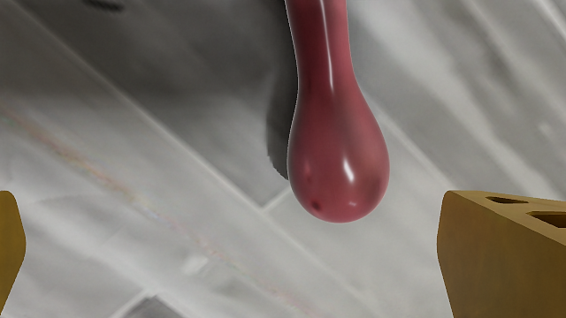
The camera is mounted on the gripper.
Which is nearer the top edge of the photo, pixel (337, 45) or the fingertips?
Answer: Pixel (337, 45).
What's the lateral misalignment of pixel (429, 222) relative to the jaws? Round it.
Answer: 3 inches to the right.
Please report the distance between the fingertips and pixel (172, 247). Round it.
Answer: 6 inches.
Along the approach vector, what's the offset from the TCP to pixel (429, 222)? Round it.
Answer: 4 inches.
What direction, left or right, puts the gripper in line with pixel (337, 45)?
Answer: Right.
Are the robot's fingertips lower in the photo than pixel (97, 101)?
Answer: Yes.
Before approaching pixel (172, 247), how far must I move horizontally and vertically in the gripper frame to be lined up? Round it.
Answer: 2 inches to the left and 4 inches down.
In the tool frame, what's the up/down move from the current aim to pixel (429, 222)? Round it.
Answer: 3 inches down.
